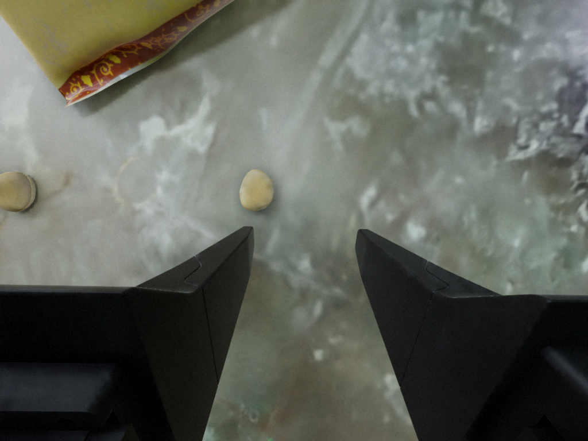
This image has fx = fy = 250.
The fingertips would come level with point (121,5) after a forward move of 73 mm.
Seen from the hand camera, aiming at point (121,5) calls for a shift up.
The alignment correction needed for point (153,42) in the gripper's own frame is 91 mm left and 87 mm up.
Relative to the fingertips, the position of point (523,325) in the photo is lower.
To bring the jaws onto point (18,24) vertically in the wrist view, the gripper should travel 93 mm up.
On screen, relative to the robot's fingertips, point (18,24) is higher.
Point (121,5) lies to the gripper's left.
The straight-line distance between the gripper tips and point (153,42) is 156 mm.
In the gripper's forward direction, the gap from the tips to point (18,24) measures 77 mm.
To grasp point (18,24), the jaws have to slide left.
